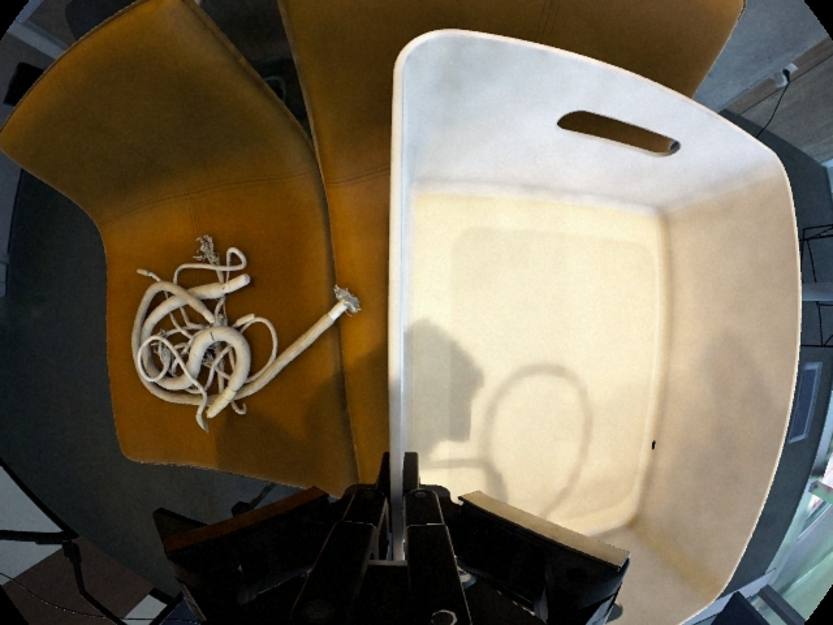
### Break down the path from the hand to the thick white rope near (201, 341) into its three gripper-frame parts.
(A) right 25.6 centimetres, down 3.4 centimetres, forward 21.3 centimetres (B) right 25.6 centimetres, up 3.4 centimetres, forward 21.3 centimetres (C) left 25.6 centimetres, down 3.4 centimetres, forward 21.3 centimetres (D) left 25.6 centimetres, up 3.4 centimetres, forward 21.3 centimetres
(D)

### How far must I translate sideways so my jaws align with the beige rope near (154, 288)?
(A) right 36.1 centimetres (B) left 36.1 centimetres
(B)

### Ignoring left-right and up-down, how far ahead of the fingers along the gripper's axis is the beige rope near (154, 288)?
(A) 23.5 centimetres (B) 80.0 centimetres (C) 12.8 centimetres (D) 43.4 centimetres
(A)

